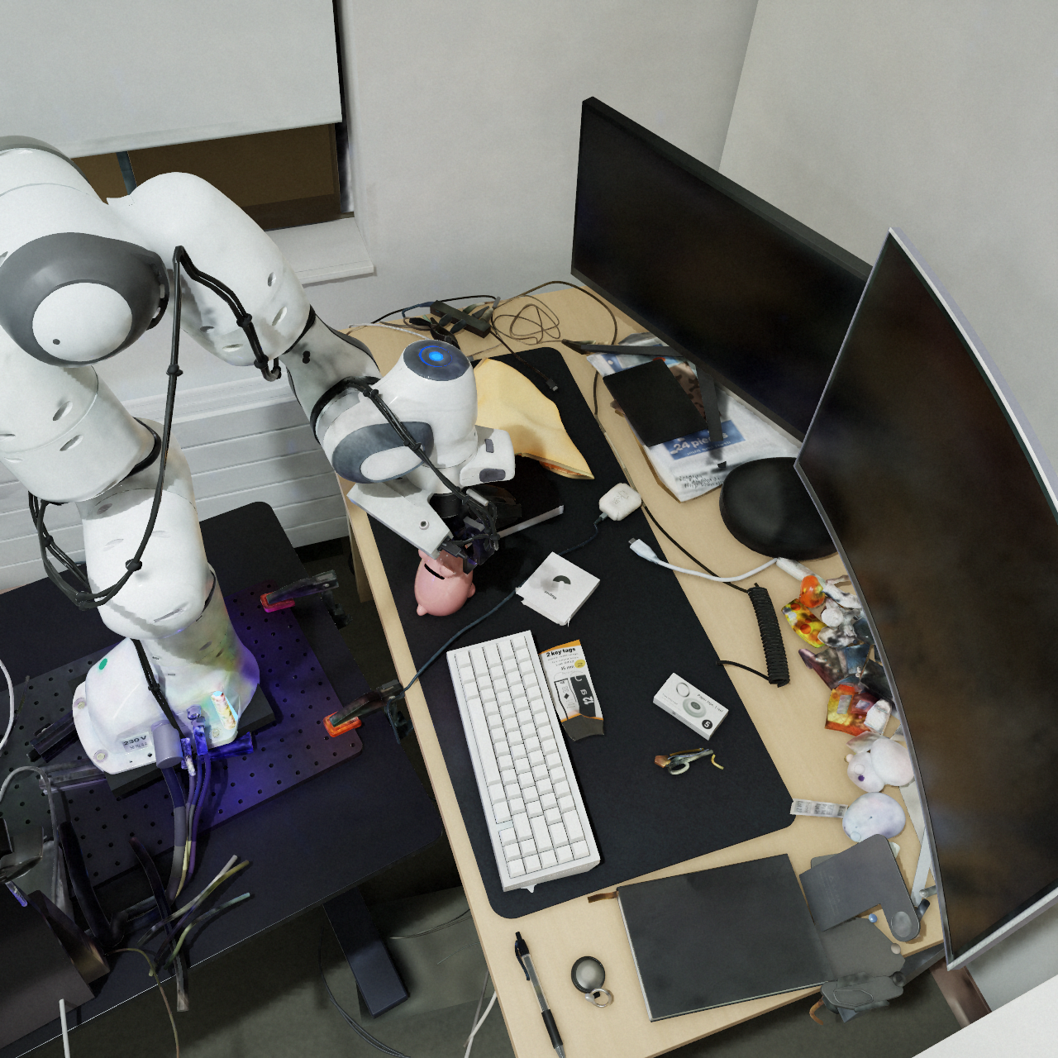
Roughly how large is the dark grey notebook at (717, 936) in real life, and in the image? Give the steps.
True span ≈ 21.4 cm
Edges: (632, 955), (810, 916)
Span in pixels = √((810 − 632)² + (955 − 916)²) = 182 px
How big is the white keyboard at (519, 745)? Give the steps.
True span ≈ 31.9 cm
Edges: (493, 639), (552, 879)
Span in pixels = √((552 − 493)² + (879 − 639)²) = 247 px
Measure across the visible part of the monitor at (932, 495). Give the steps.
True span ≈ 72.8 cm
Edges: (871, 270), (1044, 910)
Span in pixels = √((1044 − 871)² + (910 − 270)²) = 663 px
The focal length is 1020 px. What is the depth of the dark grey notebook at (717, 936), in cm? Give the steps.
Depth = focal length × true span / span in pixels = 1020 × 21.4 / 182 = 119.9 cm
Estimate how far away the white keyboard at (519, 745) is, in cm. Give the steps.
Depth = focal length × true span / span in pixels = 1020 × 31.9 / 247 = 131.7 cm
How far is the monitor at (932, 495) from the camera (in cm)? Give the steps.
Depth = focal length × true span / span in pixels = 1020 × 72.8 / 663 = 112.0 cm
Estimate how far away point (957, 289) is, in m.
1.423
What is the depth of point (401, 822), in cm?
126.3
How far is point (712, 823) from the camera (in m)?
1.250
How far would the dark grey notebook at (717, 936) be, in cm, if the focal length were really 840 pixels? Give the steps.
Depth = focal length × true span / span in pixels = 840 × 21.4 / 182 = 98.8 cm
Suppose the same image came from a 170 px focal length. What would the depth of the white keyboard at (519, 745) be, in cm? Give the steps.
Depth = focal length × true span / span in pixels = 170 × 31.9 / 247 = 22.0 cm
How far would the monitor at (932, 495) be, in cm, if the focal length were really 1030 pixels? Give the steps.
Depth = focal length × true span / span in pixels = 1030 × 72.8 / 663 = 113.1 cm
